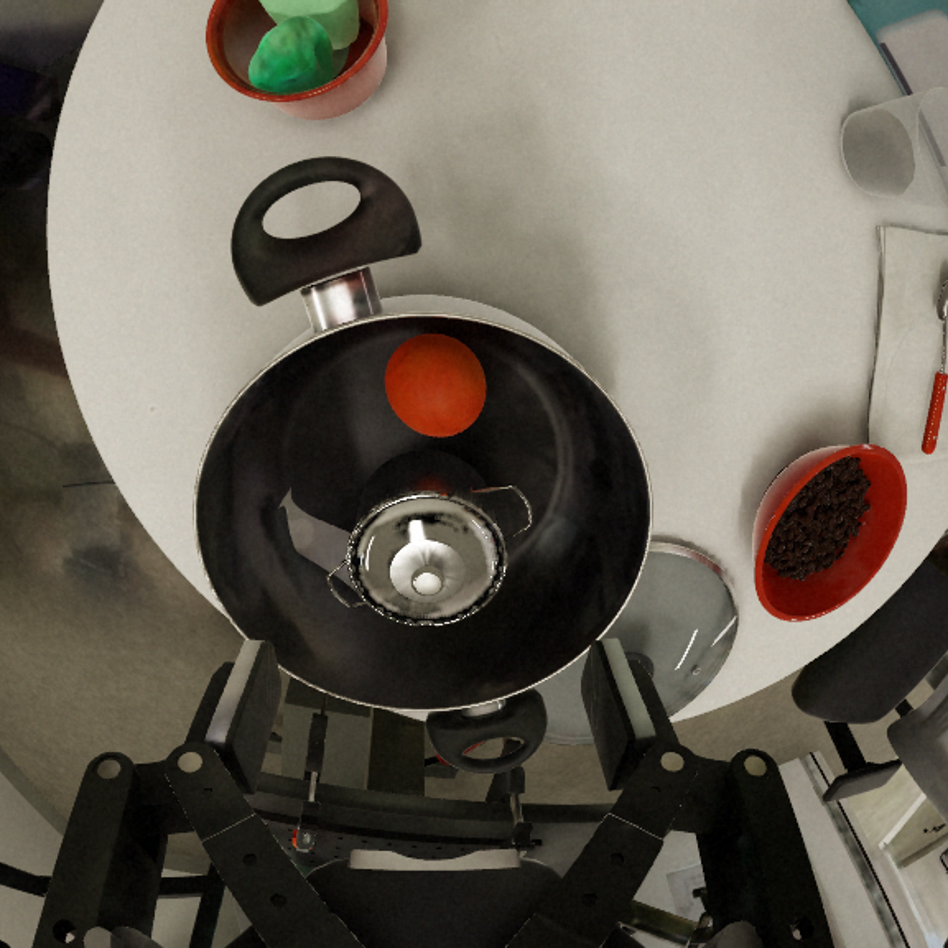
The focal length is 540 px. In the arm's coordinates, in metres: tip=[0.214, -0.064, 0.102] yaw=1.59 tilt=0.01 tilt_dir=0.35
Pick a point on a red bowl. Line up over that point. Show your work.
Red bowl: pixel (871, 552)
Going straight down, the gripper lands at: (429, 427)
Error right in the image ≈ 0.386 m
Error up in the image ≈ -0.109 m
Image right, in the arm's axes = (cos(yaw), sin(yaw)) = (cos(1.59), sin(1.59)) = (-0.019, 1.000)
Image up, in the arm's axes = (-sin(yaw), cos(yaw)) = (-1.000, -0.019)
Move = error right × image right + error up × image up = 0.386 × (-0.019, 1.000) + (-0.109) × (-1.000, -0.019) = (0.102, 0.388) m
Goal = tip + move = (0.214, -0.064) + (0.102, 0.388) = (0.316, 0.324) m
Length of the move = √(0.102² + 0.388²) = 0.401 m
Lined up before the move (within 0.02 m)? 0.401 ≥ 0.02, so no
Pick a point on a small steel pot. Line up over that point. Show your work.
Small steel pot: pixel (440, 479)
Going straight down, the gripper lands at: (429, 427)
Error right in the image ≈ 0.005 m
Error up in the image ≈ -0.030 m
Image right, in the arm's axes = (cos(yaw), sin(yaw)) = (cos(1.59), sin(1.59)) = (-0.019, 1.000)
Image up, in the arm's axes = (-sin(yaw), cos(yaw)) = (-1.000, -0.019)
Move = error right × image right + error up × image up = 0.005 × (-0.019, 1.000) + (-0.030) × (-1.000, -0.019) = (0.030, 0.006) m
Goal = tip + move = (0.214, -0.064) + (0.030, 0.006) = (0.244, -0.058) m
Length of the move = √(0.030² + 0.006²) = 0.031 m
Lined up before the move (within 0.02 m)? 0.031 ≥ 0.02, so no
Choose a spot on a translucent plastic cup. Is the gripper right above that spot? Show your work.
Translucent plastic cup: pixel (899, 157)
Going straight down, the gripper lands at: (429, 427)
Error right in the image ≈ 0.296 m
Error up in the image ≈ 0.198 m
Image right, in the arm's axes = (cos(yaw), sin(yaw)) = (cos(1.59), sin(1.59)) = (-0.019, 1.000)
Image up, in the arm's axes = (-sin(yaw), cos(yaw)) = (-1.000, -0.019)
Move = error right × image right + error up × image up = 0.296 × (-0.019, 1.000) + 0.198 × (-1.000, -0.019) = (-0.204, 0.292) m
Goal = tip + move = (0.214, -0.064) + (-0.204, 0.292) = (0.010, 0.228) m
Length of the move = √((-0.204)² + 0.292²) = 0.356 m
Lined up (within 0.02 m)? 0.356 ≥ 0.02, so no
